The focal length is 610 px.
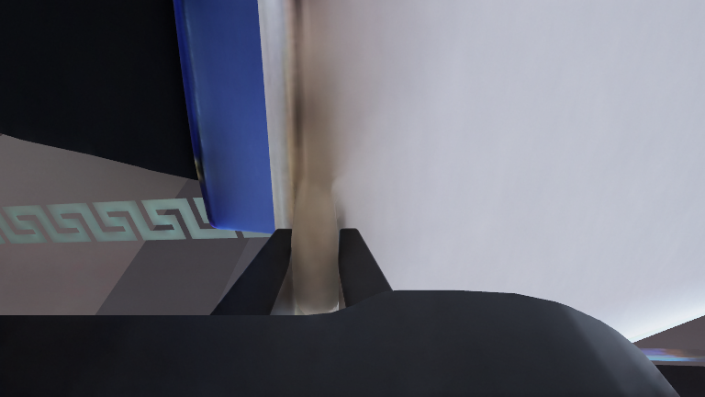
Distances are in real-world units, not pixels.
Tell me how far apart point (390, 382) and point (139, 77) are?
0.324 metres

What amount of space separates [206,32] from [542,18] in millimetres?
180

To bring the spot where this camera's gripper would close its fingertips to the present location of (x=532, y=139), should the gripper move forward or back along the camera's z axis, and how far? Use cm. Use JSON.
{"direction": "forward", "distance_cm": 2.7}

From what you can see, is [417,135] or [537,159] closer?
[417,135]

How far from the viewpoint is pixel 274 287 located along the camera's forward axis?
0.370 ft

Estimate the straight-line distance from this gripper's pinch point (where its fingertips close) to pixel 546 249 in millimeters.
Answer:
94

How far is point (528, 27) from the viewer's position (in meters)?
0.141

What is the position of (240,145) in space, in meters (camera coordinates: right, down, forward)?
(-0.058, -0.027, 0.314)

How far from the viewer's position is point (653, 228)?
215 mm

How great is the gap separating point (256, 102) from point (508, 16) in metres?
0.178

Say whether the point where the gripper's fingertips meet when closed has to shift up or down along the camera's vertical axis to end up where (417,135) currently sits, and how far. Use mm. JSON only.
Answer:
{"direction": "up", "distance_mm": 25}

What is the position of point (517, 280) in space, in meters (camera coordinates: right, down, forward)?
(0.055, 0.027, 0.202)

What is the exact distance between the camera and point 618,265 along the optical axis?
0.222 m

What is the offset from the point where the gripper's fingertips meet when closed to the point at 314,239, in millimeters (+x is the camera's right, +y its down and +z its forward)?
(1, -3, -16)

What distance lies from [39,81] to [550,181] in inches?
11.01

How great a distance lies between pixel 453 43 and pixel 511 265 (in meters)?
0.087

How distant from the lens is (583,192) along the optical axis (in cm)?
18.6

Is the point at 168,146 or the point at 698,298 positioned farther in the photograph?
the point at 168,146

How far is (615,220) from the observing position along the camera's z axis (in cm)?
20.2

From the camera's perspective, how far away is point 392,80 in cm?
13.1

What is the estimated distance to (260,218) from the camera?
342 mm

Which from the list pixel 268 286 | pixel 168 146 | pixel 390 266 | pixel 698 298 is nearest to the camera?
pixel 268 286

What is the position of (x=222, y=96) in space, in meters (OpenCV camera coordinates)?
(-0.064, -0.050, 0.297)

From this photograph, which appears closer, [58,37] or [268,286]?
[268,286]

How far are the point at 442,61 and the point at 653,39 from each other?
0.210 feet

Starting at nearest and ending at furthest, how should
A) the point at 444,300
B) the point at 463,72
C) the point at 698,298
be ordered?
the point at 444,300 < the point at 463,72 < the point at 698,298

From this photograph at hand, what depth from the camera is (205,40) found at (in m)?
0.281
